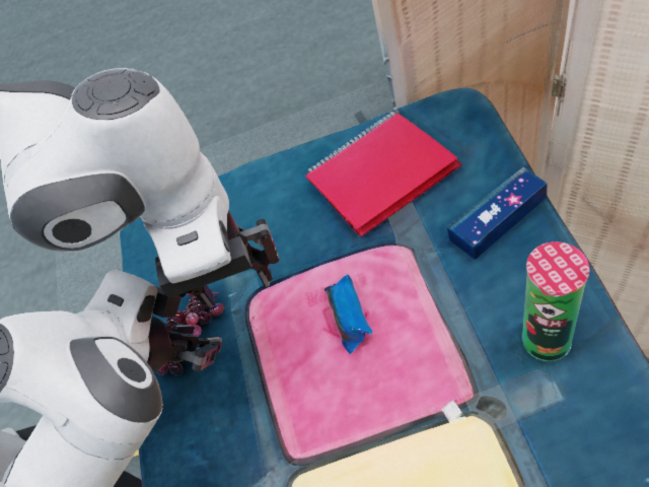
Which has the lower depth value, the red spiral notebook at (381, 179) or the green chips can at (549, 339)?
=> The green chips can.
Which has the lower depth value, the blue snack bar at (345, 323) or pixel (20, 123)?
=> Pixel (20, 123).
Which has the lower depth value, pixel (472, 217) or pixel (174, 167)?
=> Pixel (174, 167).
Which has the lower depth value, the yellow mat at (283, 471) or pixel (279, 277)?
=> The yellow mat at (283, 471).
